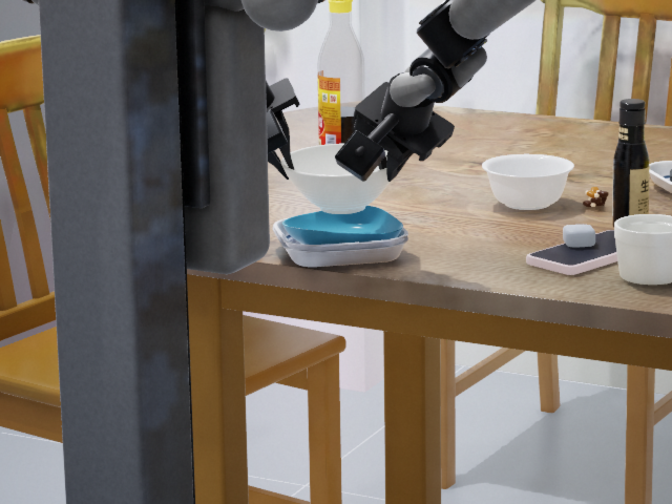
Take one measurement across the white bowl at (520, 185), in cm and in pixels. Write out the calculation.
Real size ~ 9.8 cm
Edges: (489, 182), (565, 182)
Apparent size = 565 - 489 = 76 px
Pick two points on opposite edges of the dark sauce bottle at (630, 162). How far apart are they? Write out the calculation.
Real size ~ 4.3 cm
Edges: (613, 162), (648, 163)
Apparent size = sqrt((648 - 613)**2 + (163 - 162)**2) = 35 px
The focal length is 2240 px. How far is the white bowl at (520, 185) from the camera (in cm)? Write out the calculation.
Depth = focal length * real size / apparent size = 2240 * 9.8 / 76 = 288.8 cm
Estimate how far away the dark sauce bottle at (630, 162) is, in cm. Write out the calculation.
Depth = focal length * real size / apparent size = 2240 * 4.3 / 35 = 275.2 cm
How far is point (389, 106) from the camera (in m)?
2.542
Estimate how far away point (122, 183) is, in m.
2.230
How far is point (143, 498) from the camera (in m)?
2.323
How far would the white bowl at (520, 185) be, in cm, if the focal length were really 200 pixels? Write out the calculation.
Depth = focal length * real size / apparent size = 200 * 9.8 / 76 = 25.8 cm
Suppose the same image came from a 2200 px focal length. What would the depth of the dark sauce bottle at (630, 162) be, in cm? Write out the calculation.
Depth = focal length * real size / apparent size = 2200 * 4.3 / 35 = 270.3 cm
